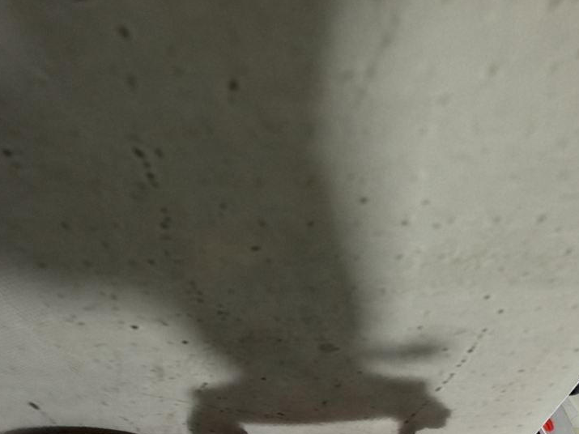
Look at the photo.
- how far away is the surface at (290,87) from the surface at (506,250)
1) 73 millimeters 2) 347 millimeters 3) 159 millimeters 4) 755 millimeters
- 1
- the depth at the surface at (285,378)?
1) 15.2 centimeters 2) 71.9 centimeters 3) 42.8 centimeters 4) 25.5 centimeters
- 1
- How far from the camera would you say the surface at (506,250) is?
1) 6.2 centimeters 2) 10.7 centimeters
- 2
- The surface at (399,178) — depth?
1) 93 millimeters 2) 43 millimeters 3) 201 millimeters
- 1
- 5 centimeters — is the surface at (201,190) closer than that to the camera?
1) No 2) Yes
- 1
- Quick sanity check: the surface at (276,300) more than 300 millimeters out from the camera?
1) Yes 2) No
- 2
